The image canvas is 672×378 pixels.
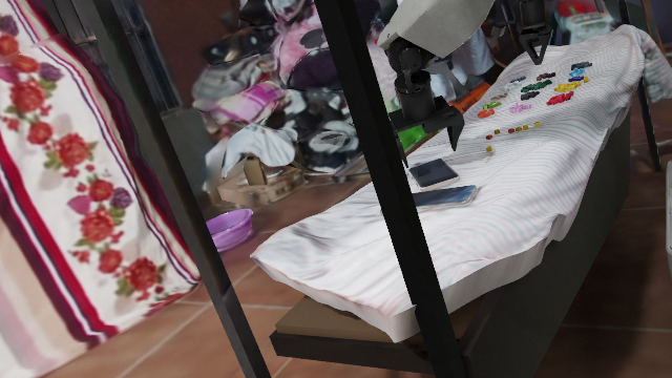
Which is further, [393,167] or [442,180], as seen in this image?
[442,180]

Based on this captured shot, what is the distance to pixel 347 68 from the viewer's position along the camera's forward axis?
487 millimetres

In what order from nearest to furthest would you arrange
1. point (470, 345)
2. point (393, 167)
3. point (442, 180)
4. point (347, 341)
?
point (393, 167) → point (470, 345) → point (347, 341) → point (442, 180)

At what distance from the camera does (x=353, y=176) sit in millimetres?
2930

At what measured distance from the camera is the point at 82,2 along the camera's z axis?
662 mm

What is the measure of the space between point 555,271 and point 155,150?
2.109ft

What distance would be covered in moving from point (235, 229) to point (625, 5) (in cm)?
178.3

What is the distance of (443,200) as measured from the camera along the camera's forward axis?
86.8 cm

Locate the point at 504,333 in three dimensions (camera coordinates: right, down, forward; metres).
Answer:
(0.211, 0.181, 0.674)

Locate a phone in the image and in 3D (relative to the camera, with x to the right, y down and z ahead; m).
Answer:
(422, 175), at (0.166, -0.025, 1.026)

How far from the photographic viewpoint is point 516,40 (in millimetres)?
1864

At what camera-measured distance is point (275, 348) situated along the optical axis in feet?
2.651

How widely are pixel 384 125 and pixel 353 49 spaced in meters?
0.077

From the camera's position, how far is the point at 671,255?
0.917m

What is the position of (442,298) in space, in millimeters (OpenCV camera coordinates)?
(113, 116, 567)

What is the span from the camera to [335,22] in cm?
47.4

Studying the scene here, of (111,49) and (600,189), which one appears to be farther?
(600,189)

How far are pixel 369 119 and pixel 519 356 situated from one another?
16.18 inches
